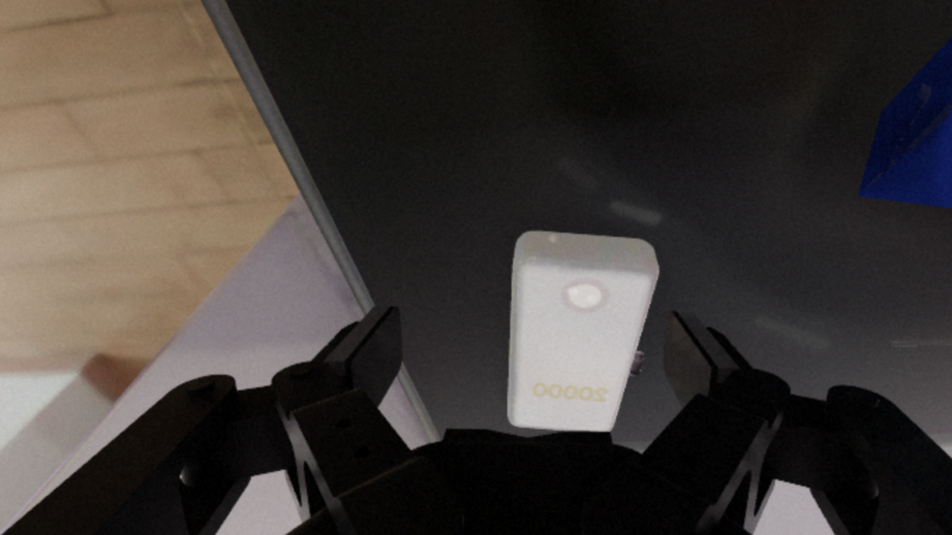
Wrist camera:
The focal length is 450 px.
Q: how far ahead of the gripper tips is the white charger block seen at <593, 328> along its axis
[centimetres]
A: 8.3 centimetres from the fingertips.
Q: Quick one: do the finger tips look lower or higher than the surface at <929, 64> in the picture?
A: The finger tips are lower in the picture.
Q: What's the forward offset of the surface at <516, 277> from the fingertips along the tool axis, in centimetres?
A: Roughly 7.3 centimetres.
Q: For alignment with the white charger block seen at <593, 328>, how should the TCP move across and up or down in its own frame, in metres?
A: Move 0.031 metres right and 0.039 metres down.
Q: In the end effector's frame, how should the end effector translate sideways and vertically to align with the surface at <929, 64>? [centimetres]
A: Shift 14.5 centimetres right and 8.8 centimetres up.
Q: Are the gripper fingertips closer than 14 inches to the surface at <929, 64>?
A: yes
